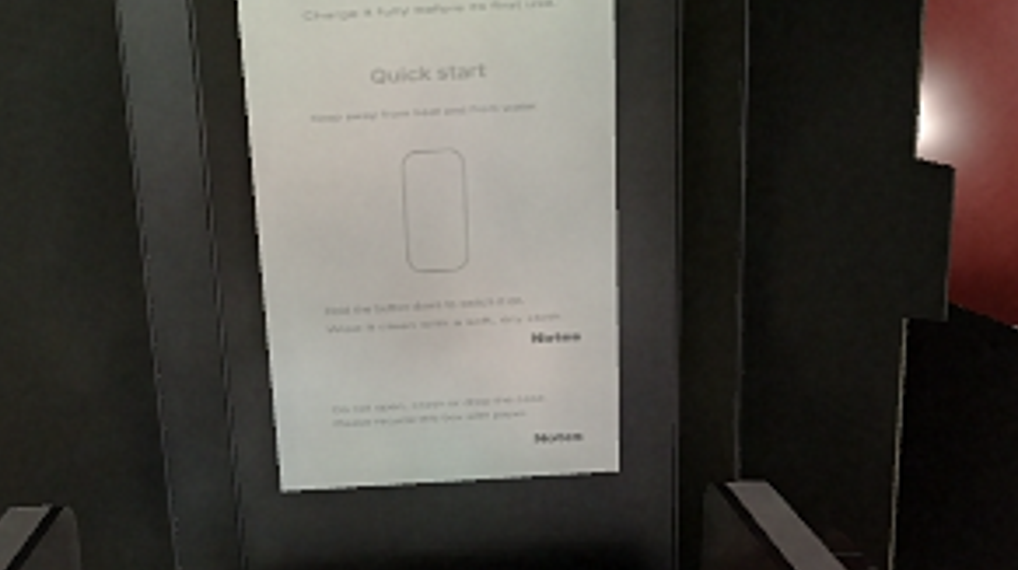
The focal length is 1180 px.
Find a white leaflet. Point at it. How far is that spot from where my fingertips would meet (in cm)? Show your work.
Where the fingertips would meet: pixel (393, 554), depth ≈ 15.2 cm
White leaflet: pixel (425, 291), depth ≈ 23.5 cm
Ahead = object depth - fingertip depth = 23.5 - 15.2 = 8.3 cm
Right of the fingertips ≈ 0.4 cm
Down from the fingertips ≈ -3.7 cm
Straight-line distance = √(ahead² + right² + down²) = √(8.3² + 0.4² + (-3.7)²) = 9.1 cm
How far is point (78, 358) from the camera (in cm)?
21.9
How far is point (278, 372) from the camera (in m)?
0.238
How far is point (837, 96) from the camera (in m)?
0.199
